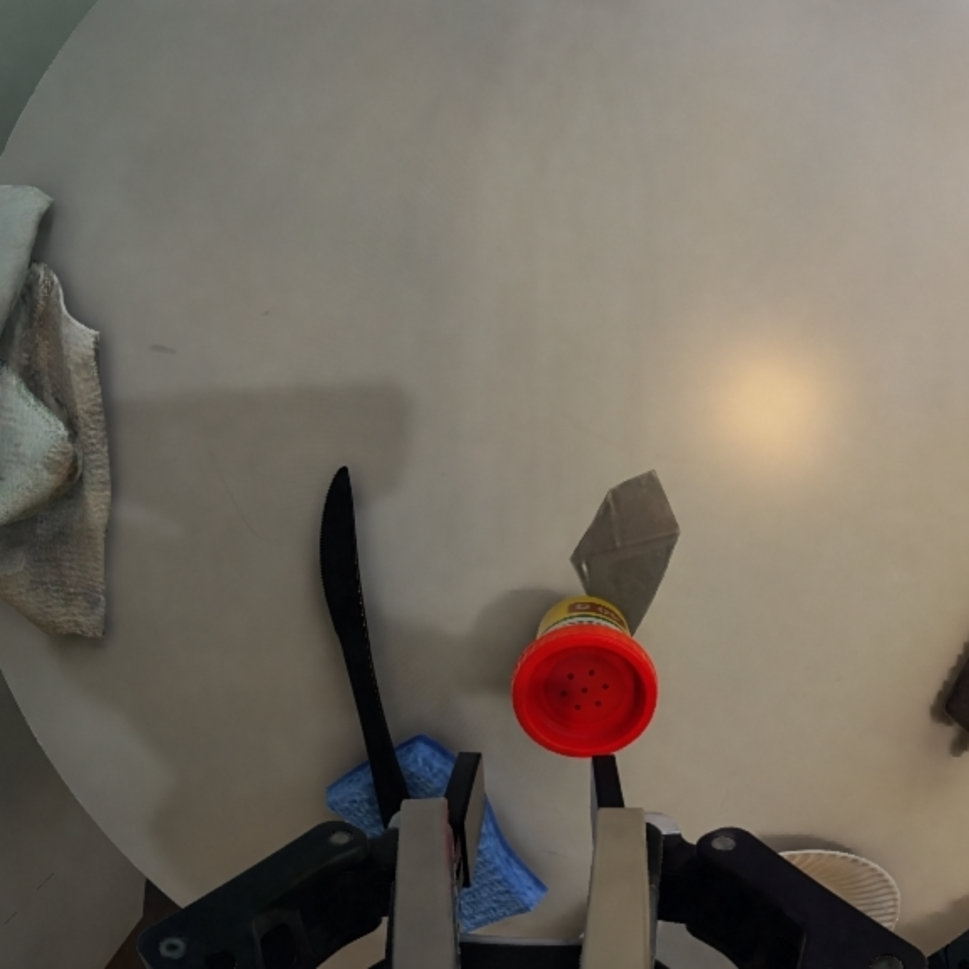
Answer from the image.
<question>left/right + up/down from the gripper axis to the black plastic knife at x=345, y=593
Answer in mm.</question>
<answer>left: 84mm, then up: 37mm</answer>
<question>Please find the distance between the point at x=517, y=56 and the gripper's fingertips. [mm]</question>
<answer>approximately 283mm</answer>
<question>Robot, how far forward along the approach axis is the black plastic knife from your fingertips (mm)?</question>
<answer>approximately 81mm</answer>
